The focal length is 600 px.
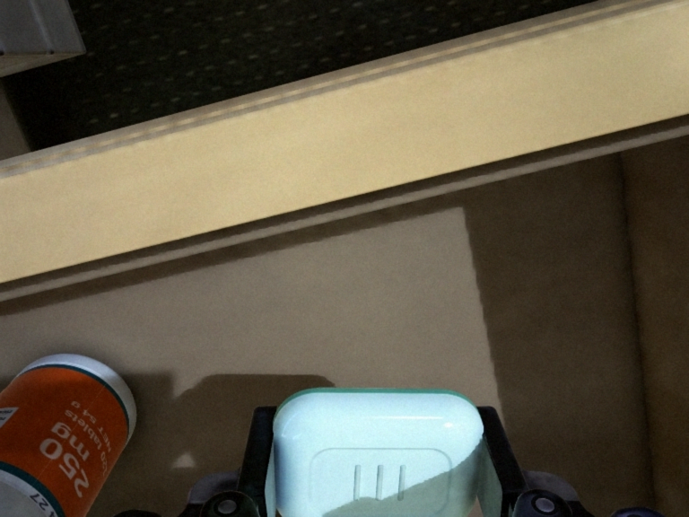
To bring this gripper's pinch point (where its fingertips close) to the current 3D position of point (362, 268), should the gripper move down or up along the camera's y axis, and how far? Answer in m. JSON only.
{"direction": "up", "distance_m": 0.046}

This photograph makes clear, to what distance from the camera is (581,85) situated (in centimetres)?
9.7

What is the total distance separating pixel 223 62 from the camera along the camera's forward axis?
0.730 meters

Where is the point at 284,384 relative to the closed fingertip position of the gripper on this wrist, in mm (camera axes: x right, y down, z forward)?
(-33, 2, 62)

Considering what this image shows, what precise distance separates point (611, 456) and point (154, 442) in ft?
0.639

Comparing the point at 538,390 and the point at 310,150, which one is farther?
the point at 538,390

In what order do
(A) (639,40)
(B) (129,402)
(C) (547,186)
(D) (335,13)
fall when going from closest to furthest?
1. (A) (639,40)
2. (C) (547,186)
3. (B) (129,402)
4. (D) (335,13)

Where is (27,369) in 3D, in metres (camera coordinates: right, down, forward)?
(-0.122, 0.043, 0.229)

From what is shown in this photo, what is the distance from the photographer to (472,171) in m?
0.125

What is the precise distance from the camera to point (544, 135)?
0.328ft

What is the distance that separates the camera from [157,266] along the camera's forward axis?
0.743 feet

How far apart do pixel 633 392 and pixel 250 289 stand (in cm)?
16.1

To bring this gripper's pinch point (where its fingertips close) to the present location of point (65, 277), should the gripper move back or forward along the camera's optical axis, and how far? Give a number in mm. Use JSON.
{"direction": "back", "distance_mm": 49}

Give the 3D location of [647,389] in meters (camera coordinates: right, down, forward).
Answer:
(0.122, 0.053, 0.240)

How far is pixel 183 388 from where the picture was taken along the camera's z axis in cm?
24.4

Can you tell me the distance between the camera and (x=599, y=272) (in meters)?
0.227

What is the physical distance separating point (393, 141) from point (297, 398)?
0.277 ft

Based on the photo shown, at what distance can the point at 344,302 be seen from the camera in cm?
23.1

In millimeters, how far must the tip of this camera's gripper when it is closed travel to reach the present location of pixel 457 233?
79

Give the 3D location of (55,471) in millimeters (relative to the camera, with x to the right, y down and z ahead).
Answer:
(-90, 66, 185)

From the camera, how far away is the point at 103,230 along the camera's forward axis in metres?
0.107

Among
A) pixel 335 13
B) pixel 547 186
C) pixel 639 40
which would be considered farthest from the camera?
pixel 335 13

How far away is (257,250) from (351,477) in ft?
0.316

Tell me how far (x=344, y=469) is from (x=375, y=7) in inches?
25.87

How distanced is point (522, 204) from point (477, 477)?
101 millimetres

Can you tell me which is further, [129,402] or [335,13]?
[335,13]

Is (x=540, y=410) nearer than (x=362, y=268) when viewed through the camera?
No
